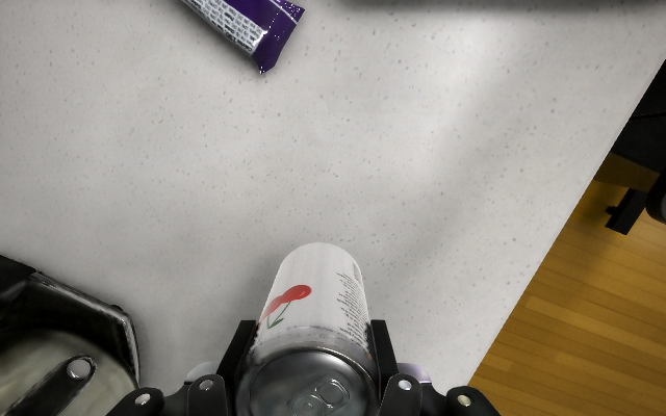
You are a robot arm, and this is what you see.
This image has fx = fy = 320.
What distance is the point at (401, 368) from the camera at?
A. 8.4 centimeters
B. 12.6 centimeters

B

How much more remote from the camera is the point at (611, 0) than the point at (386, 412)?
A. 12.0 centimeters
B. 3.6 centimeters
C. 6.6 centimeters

A

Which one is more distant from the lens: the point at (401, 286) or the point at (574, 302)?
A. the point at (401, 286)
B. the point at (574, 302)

B

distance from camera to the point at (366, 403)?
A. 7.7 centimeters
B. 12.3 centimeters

B

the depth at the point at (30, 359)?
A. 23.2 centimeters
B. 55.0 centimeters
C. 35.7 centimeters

A

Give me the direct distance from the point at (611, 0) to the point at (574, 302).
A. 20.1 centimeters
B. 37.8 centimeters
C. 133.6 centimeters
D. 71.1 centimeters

C

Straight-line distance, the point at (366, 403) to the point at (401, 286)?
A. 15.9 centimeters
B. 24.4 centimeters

A

